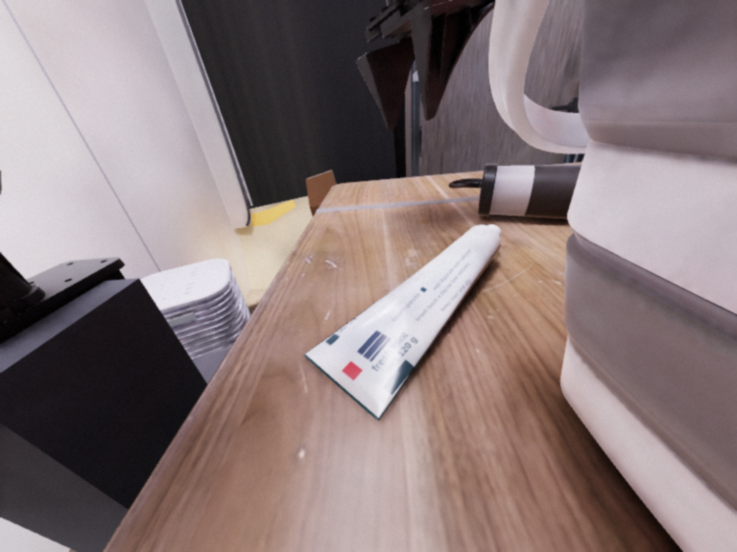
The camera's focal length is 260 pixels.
**Question:** Range to the white toothpaste tube seen at (369, 347) in centimeters? Format: JSON
**Answer:** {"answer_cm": 15.1}

**Question:** So how far away from us is the surface at (637, 258) in this picture in centimeters? Format: JSON
**Answer:** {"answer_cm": 6.3}

**Question:** What depth would a depth sensor at the camera report for the surface at (387, 417) in centimeters? Format: JSON
**Answer:** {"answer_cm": 12.2}

**Question:** Between the surface at (426, 551) and the surface at (431, 203), which is further from where the shot was taken? Format: JSON
**Answer:** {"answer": "surface at (431, 203)"}

**Question:** From where this photo was taken, how far away is the surface at (64, 385) in centimeters? Format: JSON
**Answer:** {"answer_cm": 20.7}

**Question:** Depth reading at the surface at (370, 186) in centimeters? Format: JSON
**Answer:** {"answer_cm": 55.4}

**Question:** Tell me how far into the scene the surface at (376, 204) sits, measured from the camera. Report lengths in centimeters. Format: JSON
**Answer:** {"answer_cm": 43.0}

**Question:** Next, the distance between the white toothpaste tube seen at (369, 347) and the surface at (376, 204). Report lengths in centimeters. Format: JSON
**Answer:** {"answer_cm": 32.3}

